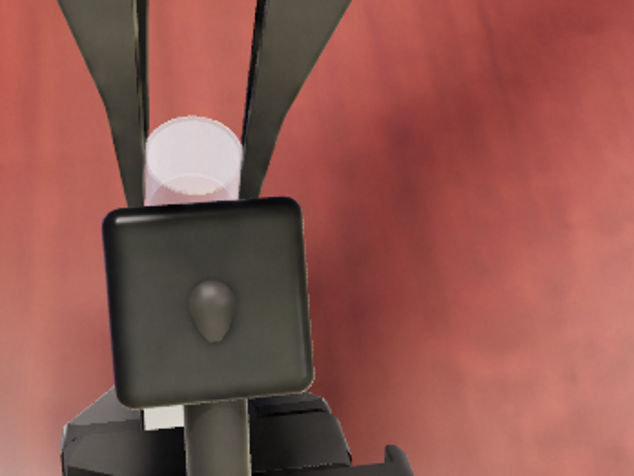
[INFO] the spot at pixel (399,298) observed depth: 50.5 centimetres
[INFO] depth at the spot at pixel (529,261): 52.2 centimetres
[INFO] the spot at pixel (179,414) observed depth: 37.9 centimetres
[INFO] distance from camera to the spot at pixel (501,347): 49.7 centimetres
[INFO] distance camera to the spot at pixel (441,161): 54.7 centimetres
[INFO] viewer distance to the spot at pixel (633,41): 60.0 centimetres
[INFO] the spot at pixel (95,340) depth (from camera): 48.0 centimetres
